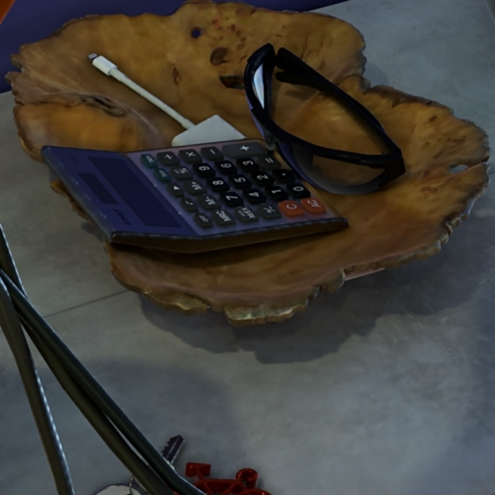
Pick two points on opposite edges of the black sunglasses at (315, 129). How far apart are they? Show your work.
Actual span: about 5.7 cm
Edge pixels: (288, 167), (344, 91)
Span in pixels = sqrt((344 - 288)^2 + (167 - 91)^2) = 94 px
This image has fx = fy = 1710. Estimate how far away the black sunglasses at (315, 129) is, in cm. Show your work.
Distance = focal length * actual span / span in pixels = 1710 * 5.7 / 94 = 103.7 cm
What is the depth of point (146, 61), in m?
1.05
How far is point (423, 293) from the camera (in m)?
0.92
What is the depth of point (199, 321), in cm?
90.4
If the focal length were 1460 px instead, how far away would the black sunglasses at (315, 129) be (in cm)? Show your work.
Distance = focal length * actual span / span in pixels = 1460 * 5.7 / 94 = 88.5 cm
